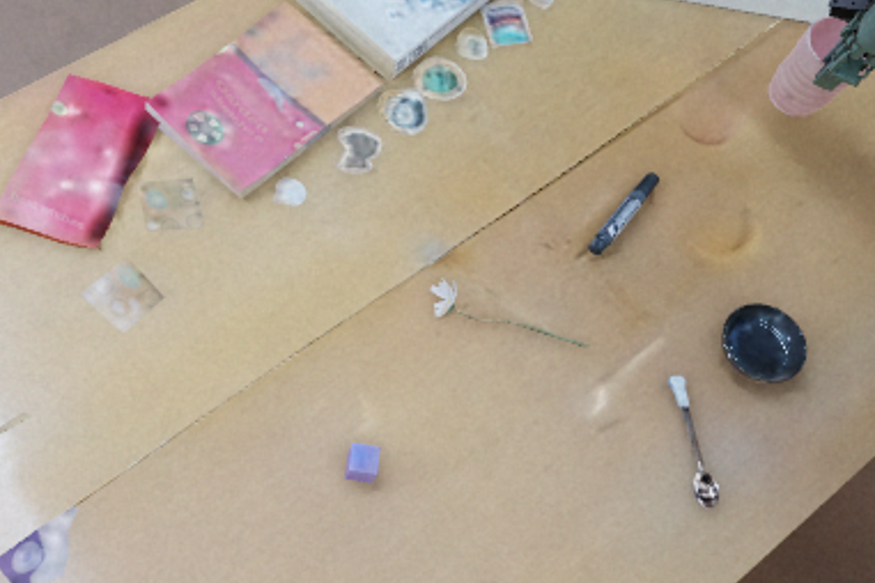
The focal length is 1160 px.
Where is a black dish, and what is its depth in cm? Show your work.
Location: (747, 329)
Edges: (721, 343), (805, 343)
Size in the image = 805 − 721 = 84 px
True size ≈ 8.8 cm
Depth = focal length × true size ÷ size in the image = 1160 × 8.8 ÷ 84 = 121.5 cm
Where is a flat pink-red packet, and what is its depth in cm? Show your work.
Location: (65, 189)
Edges: (32, 141), (124, 185)
Size in the image = √((124 − 32)² + (185 − 141)²) = 102 px
True size ≈ 11.6 cm
Depth = focal length × true size ÷ size in the image = 1160 × 11.6 ÷ 102 = 131.9 cm
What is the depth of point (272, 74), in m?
1.335
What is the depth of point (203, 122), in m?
1.298
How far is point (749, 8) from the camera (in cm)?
147.0
